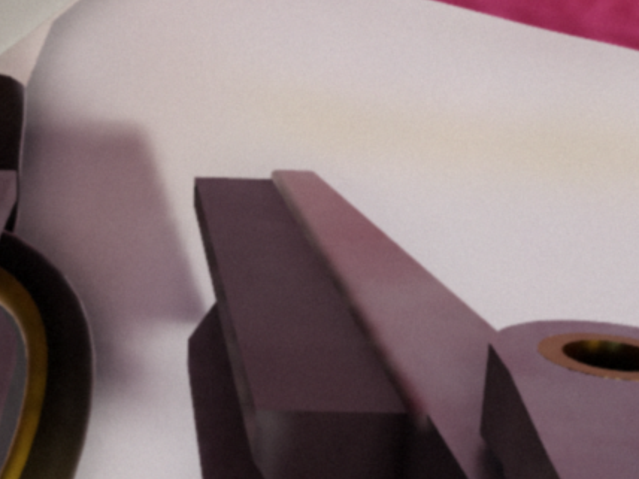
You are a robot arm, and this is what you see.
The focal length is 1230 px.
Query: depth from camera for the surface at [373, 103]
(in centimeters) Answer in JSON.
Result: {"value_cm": 15.9}
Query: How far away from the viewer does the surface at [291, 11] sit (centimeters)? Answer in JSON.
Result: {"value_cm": 16.3}
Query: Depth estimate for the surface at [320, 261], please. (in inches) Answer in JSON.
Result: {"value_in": 3.5}
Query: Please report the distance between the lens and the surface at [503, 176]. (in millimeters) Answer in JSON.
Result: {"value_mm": 157}
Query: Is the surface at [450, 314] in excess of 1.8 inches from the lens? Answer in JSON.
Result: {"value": true}
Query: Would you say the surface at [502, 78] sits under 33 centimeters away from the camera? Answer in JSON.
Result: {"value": true}
